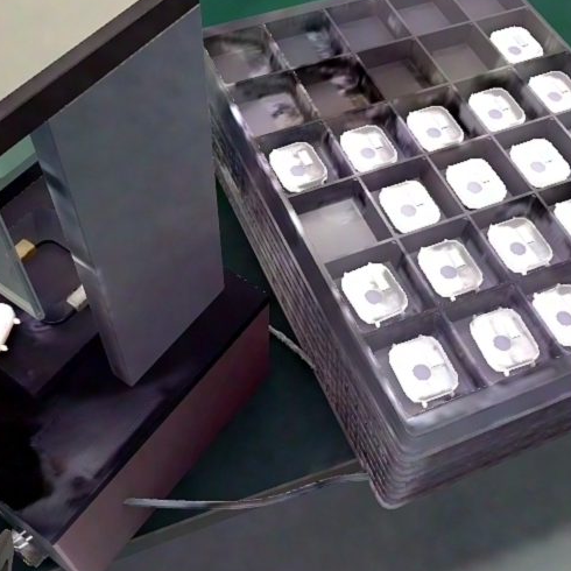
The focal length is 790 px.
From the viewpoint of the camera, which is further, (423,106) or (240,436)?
(423,106)

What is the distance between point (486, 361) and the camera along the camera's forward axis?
1.844 feet

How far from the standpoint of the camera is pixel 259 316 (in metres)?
0.571

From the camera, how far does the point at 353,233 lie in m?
0.625

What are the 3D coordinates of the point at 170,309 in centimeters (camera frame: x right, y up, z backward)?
(-7.4, -1.5, -51.0)

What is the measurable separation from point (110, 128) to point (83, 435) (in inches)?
8.80

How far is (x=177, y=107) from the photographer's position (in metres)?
0.398

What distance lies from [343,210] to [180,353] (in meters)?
0.189

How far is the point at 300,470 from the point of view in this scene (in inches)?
24.32

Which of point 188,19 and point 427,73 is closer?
point 188,19

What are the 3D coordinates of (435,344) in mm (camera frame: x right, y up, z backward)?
(107, -42, -560)

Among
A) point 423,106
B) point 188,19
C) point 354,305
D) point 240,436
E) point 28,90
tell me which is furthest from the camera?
point 423,106

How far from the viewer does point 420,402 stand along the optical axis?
543mm

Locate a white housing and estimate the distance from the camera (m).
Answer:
[301,173], 0.659 m

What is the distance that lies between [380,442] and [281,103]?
32.1cm

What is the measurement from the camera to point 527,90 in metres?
0.696

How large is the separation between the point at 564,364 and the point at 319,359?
0.189 metres

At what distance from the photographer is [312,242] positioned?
619 mm
